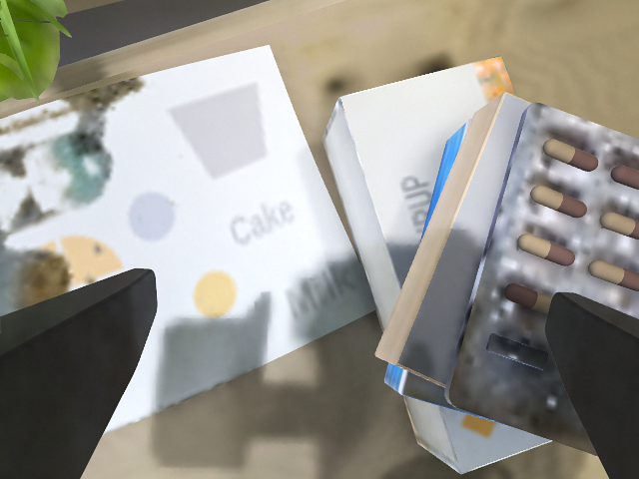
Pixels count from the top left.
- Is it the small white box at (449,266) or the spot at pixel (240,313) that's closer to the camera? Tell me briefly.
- The small white box at (449,266), it seems.
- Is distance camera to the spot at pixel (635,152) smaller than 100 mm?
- No
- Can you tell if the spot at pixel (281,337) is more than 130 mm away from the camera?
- Yes
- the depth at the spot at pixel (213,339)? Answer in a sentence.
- I'd say 248 mm.
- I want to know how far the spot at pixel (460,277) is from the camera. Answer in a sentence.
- Its depth is about 160 mm.
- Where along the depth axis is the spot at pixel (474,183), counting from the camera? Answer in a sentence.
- It's about 166 mm away.
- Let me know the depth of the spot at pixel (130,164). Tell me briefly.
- Maybe 256 mm.
